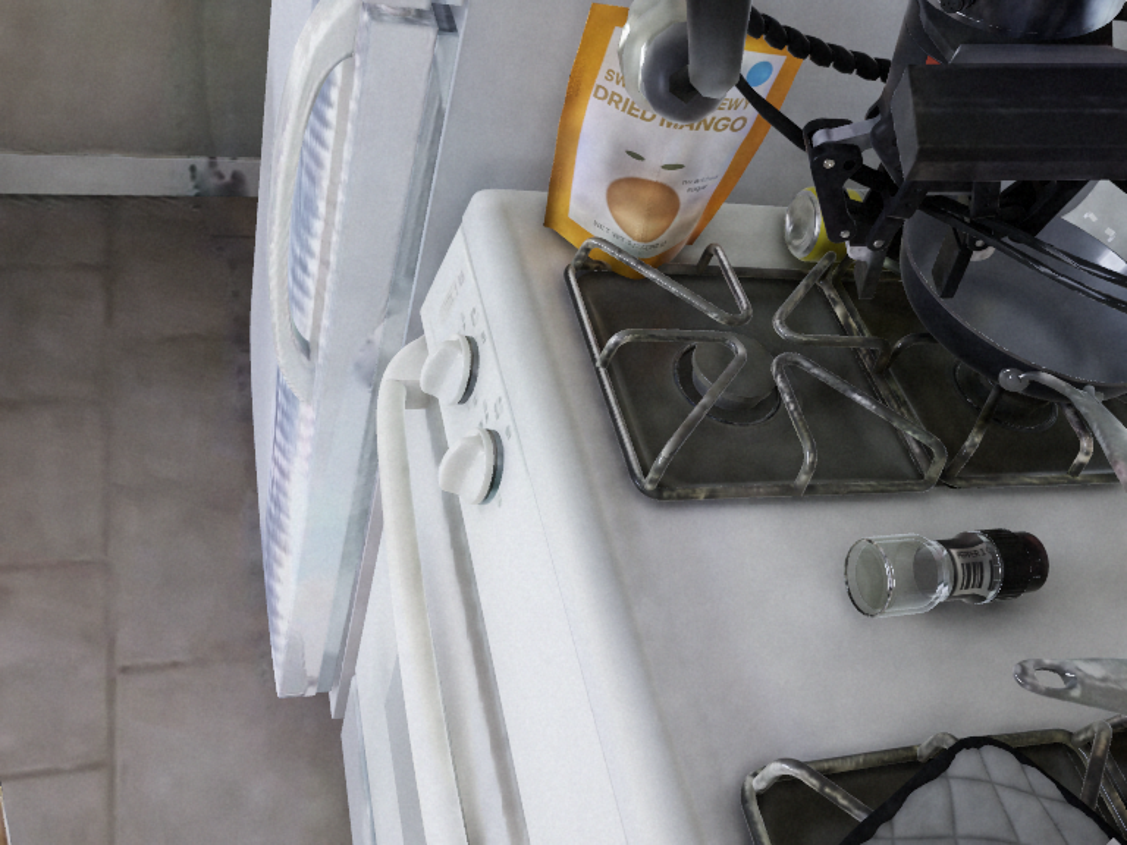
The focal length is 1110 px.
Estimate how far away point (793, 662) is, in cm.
62.0
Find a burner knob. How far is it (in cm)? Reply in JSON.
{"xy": [476, 480], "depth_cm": 72.5}
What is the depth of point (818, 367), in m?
0.734
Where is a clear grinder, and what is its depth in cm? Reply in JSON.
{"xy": [875, 583], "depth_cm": 63.3}
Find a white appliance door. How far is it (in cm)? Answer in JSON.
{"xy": [341, 279], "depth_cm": 90.7}
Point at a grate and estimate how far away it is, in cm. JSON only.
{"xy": [619, 427], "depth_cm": 69.8}
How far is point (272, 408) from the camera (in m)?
1.381
